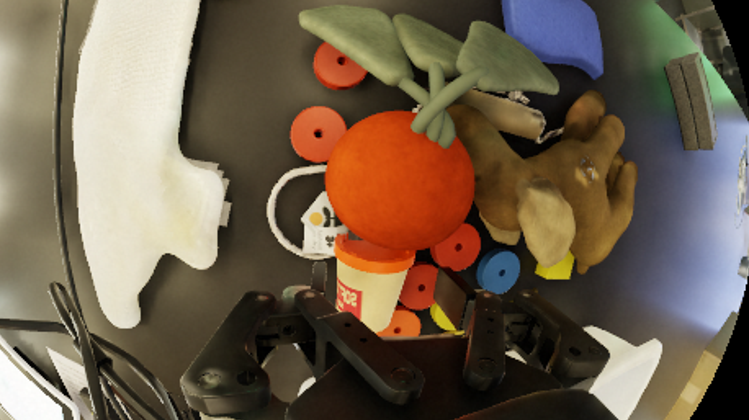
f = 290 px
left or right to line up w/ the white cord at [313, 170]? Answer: left
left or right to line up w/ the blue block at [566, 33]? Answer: right
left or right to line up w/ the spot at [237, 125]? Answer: left
